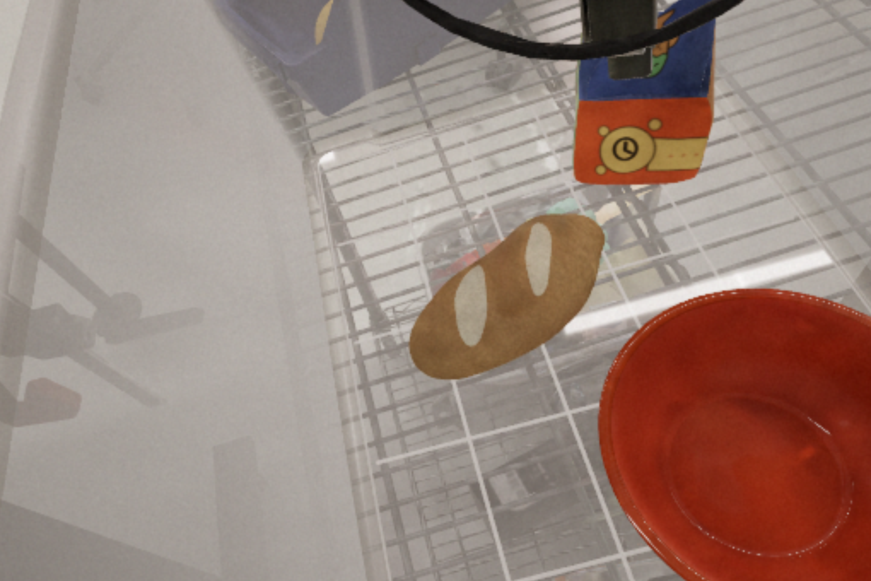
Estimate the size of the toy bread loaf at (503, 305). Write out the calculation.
Real span ≈ 13.9 cm
Endpoints: (418, 370), (603, 230)
Apparent span = √((603 − 418)² + (370 − 230)²) = 232 px
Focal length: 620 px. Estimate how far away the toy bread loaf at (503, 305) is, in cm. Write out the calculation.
Depth = focal length × real span ÷ apparent span = 620 × 13.9 ÷ 232 = 37.1 cm
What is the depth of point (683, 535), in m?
0.305
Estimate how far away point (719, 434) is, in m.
0.337
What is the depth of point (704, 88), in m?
0.367
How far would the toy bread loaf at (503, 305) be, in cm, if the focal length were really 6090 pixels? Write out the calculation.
Depth = focal length × real span ÷ apparent span = 6090 × 13.9 ÷ 232 = 364.9 cm
